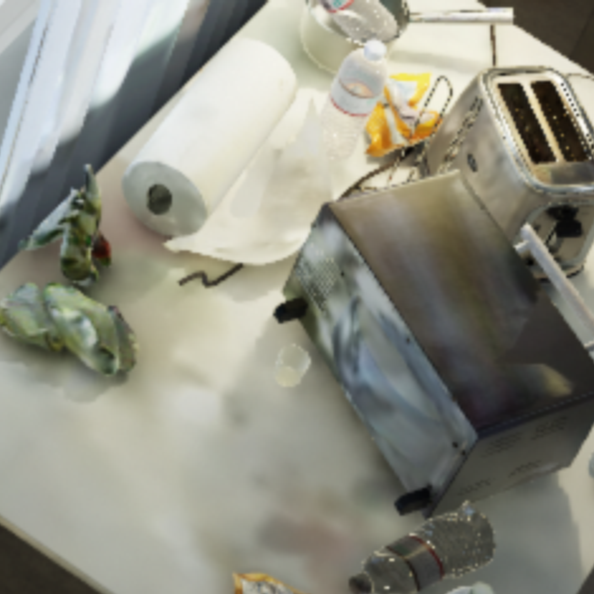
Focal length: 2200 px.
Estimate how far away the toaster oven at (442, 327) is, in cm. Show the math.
Actual span ≈ 40.5 cm
Edge pixels: (358, 194), (536, 477)
Apparent span = √((536 - 358)² + (477 - 194)²) = 334 px
Depth = focal length × actual span / apparent span = 2200 × 40.5 / 334 = 266.8 cm
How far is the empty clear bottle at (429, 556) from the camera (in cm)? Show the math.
Actual span ≈ 6.9 cm
Edge pixels: (417, 530), (440, 581)
Apparent span = √((440 - 417)² + (581 - 530)²) = 56 px
Depth = focal length × actual span / apparent span = 2200 × 6.9 / 56 = 271.1 cm
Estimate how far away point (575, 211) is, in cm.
282.7
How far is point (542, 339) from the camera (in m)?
2.60
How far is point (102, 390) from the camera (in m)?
2.62
